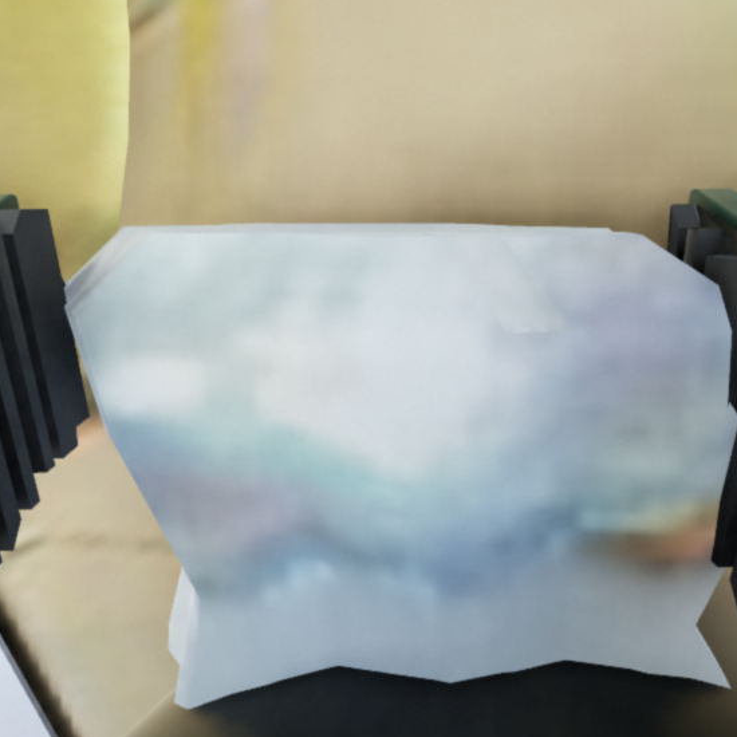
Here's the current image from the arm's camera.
Guess how far the point at [176, 149] is from the lens. [cm] Leave out the unit.
11.2
Guess how far the point at [734, 39] is from the lens. [cm] Leave out the unit.
8.8
Guess how far the point at [351, 721] is from the lens. [cm] Leave out the unit.
5.7
Guess how far the point at [351, 173] is from the lens. [cm] Leave out the unit.
10.5
